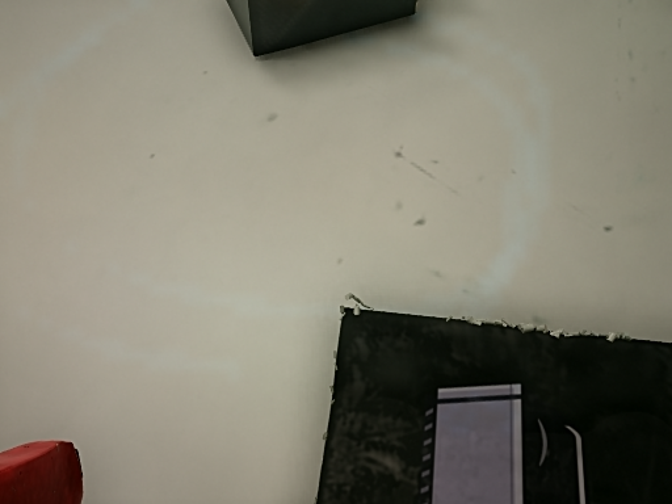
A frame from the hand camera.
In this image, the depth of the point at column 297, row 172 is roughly 168 millimeters.
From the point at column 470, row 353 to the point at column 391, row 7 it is 115 millimeters.
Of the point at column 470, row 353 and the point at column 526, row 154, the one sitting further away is the point at column 526, row 154.
